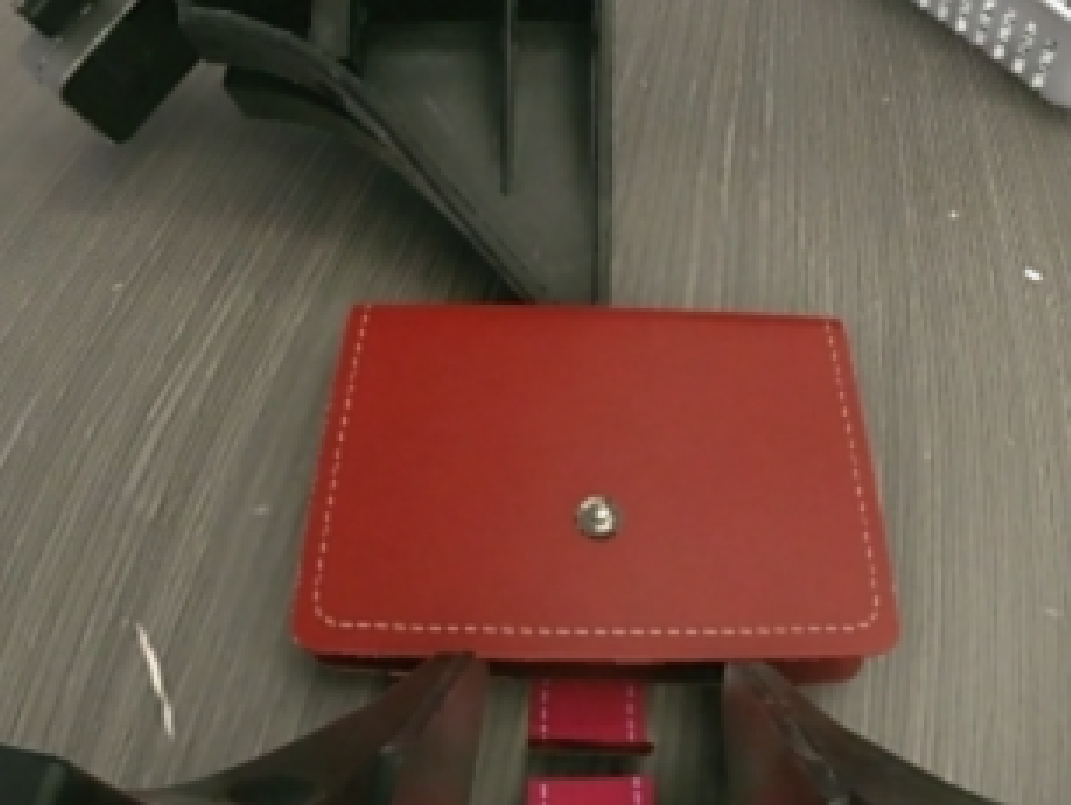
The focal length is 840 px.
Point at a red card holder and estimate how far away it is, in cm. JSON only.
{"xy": [757, 523], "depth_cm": 14.7}
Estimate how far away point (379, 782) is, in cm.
8.5
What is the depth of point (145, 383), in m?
0.184
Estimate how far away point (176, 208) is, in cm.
21.6
